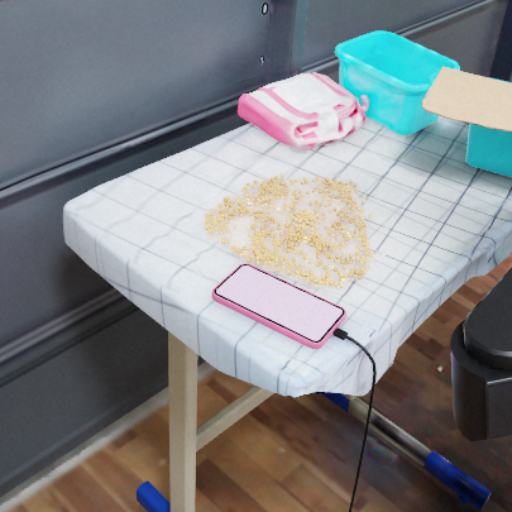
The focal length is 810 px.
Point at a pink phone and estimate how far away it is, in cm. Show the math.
Position in the image: (292, 309)
Edges: (222, 279), (333, 331)
Apparent size = √((333 - 222)² + (331 - 279)²) = 123 px
Actual size ≈ 15.6 cm
Depth = focal length · actual size / apparent size = 810 · 15.6 / 123 = 102.7 cm
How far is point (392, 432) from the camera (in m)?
1.741
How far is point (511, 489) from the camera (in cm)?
172.1
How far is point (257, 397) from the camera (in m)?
1.469
